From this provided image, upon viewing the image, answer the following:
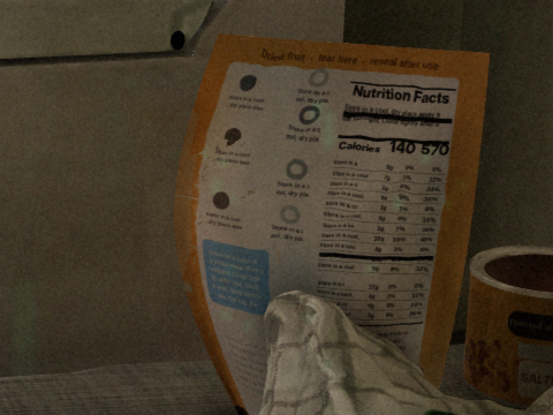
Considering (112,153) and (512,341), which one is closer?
(512,341)

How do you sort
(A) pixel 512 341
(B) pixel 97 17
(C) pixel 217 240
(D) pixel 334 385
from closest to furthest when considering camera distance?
1. (D) pixel 334 385
2. (C) pixel 217 240
3. (A) pixel 512 341
4. (B) pixel 97 17

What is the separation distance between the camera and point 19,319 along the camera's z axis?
1227mm

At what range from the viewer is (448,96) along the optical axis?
100.3cm

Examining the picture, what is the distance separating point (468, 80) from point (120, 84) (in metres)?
0.28

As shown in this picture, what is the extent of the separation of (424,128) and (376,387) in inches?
5.41

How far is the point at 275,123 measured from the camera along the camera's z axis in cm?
101.3

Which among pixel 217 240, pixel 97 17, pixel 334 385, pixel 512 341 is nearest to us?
pixel 334 385

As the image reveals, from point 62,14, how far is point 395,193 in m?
0.27

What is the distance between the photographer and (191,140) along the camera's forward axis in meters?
1.02

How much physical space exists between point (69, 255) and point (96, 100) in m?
0.09

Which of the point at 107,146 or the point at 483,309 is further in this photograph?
the point at 107,146

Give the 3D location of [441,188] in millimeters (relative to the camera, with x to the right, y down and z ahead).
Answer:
(76, -9, 1011)

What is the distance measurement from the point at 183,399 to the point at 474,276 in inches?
6.32

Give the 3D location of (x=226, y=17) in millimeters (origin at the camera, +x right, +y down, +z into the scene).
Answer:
(-28, -107, 1234)

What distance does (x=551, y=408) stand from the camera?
1.03m

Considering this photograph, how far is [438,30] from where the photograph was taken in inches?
57.60

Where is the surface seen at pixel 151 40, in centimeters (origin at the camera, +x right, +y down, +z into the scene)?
(-7.0, -9.3, 121.9)

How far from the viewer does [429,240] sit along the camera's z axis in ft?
3.33

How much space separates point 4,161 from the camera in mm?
1198

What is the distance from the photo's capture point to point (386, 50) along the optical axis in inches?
39.48

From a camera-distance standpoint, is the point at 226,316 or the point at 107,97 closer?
the point at 226,316

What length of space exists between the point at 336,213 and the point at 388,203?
24 millimetres
